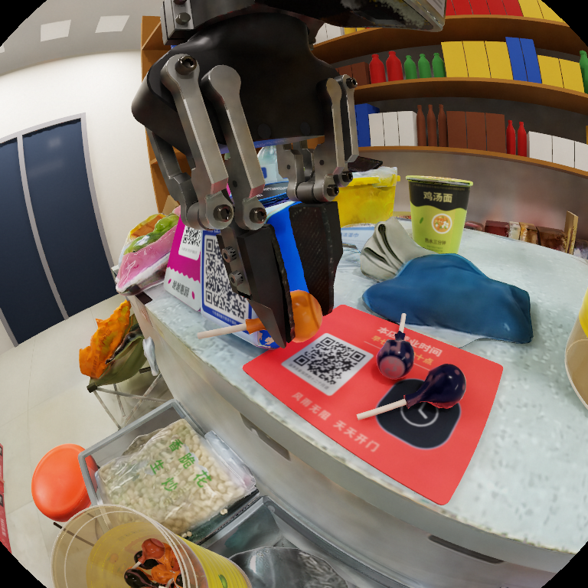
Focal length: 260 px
[INFO] camera range to pixel (416,283): 24.0 cm
[INFO] depth of the blue lollipop at (435,390): 12.6 cm
[INFO] which farther the grey cloth at (391,243) vs pixel (188,161): The grey cloth at (391,243)
[INFO] depth separation the blue cloth at (451,305) to the green noodle cup at (427,198): 11.5 cm
[INFO] depth to pixel (225,115): 6.2 cm
[INFO] dist the camp chair at (119,363) to the blue lollipop at (435,390): 142.2 cm
[INFO] Euclidean the grey cloth at (391,243)–pixel (234,266): 23.9 cm
[INFO] depth of the camp chair at (119,363): 111.8 cm
